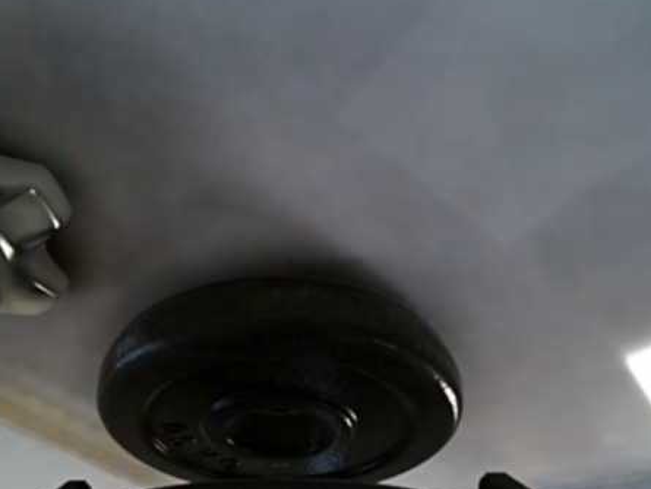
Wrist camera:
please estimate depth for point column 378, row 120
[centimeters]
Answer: 7.5 centimeters
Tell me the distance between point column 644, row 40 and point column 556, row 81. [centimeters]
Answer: 1.0 centimeters
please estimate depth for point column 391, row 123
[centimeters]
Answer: 7.6 centimeters
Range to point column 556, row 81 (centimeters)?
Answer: 7.4 centimeters
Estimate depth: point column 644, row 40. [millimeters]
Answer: 71 millimeters
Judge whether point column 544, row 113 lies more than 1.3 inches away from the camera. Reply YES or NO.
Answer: YES
